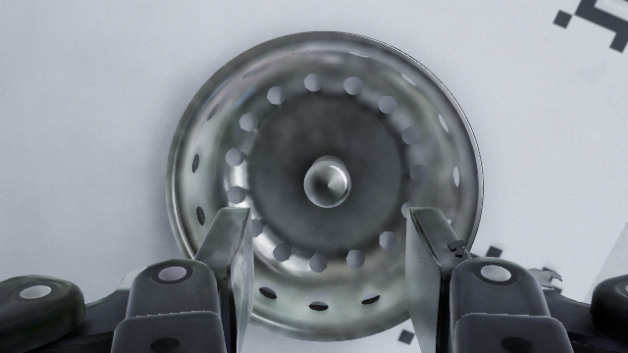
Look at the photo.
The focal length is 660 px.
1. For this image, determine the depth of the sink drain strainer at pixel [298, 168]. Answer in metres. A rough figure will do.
I'd say 0.20 meters.
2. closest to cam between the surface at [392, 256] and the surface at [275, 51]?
The surface at [275, 51] is closer to the camera.
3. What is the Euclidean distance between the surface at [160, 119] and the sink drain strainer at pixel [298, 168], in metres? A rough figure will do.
Roughly 0.04 meters in a straight line.
